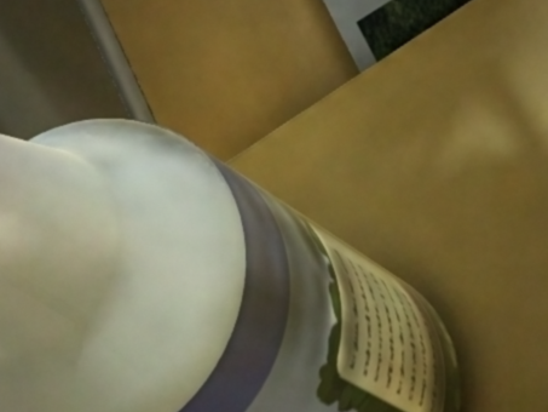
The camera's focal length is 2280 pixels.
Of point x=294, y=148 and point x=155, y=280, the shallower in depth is point x=155, y=280.
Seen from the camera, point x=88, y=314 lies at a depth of 52.5 centimetres.
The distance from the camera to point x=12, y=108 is 101.6 centimetres.
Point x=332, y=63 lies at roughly 76.5 centimetres from the camera.
